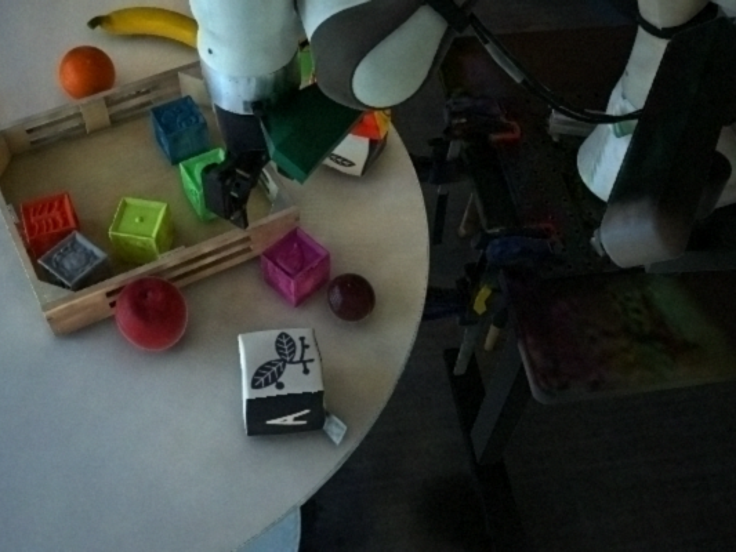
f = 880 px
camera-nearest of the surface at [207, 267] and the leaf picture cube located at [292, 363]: leaf picture cube located at [292, 363]
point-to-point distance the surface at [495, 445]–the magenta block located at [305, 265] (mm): 998
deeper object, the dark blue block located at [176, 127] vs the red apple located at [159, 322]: dark blue block
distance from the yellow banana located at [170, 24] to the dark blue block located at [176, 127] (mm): 220
